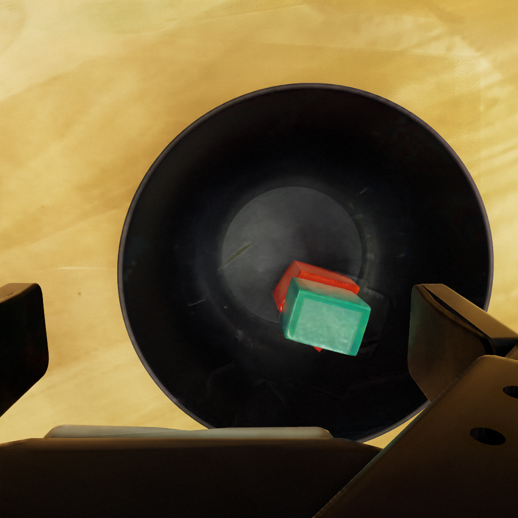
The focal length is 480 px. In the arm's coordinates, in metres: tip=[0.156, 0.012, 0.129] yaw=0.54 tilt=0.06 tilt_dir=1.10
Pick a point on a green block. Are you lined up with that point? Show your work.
Green block: at (321, 320)
Spot straight below the gripper: (232, 234)
Gap right in the image ≈ 0.039 m
Gap up in the image ≈ -0.029 m
Image right, in the arm's axes = (cos(yaw), sin(yaw)) = (cos(0.54), sin(0.54)) = (0.858, 0.514)
Image up, in the arm's axes = (-sin(yaw), cos(yaw)) = (-0.514, 0.858)
Move = gap right · image right + gap up · image up = 0.039 · (0.858, 0.514) + (-0.029) · (-0.514, 0.858) = (0.048, -0.005) m
Goal = tip + move = (0.156, 0.012) + (0.048, -0.005) = (0.204, 0.007) m
Length of the move = √(0.048² + (-0.005)²) = 0.048 m
Lined up (within 0.02 m)? 0.048 ≥ 0.02, so no
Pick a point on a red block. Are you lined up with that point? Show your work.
Red block: at (335, 277)
Spot straight below the gripper: (232, 234)
Gap right in the image ≈ 0.055 m
Gap up in the image ≈ -0.020 m
Image right, in the arm's axes = (cos(yaw), sin(yaw)) = (cos(0.54), sin(0.54)) = (0.858, 0.514)
Image up, in the arm's axes = (-sin(yaw), cos(yaw)) = (-0.514, 0.858)
Move = gap right · image right + gap up · image up = 0.055 · (0.858, 0.514) + (-0.020) · (-0.514, 0.858) = (0.057, 0.011) m
Goal = tip + move = (0.156, 0.012) + (0.057, 0.011) = (0.213, 0.023) m
Length of the move = √(0.057² + 0.011²) = 0.058 m
Lined up (within 0.02 m)? 0.058 ≥ 0.02, so no
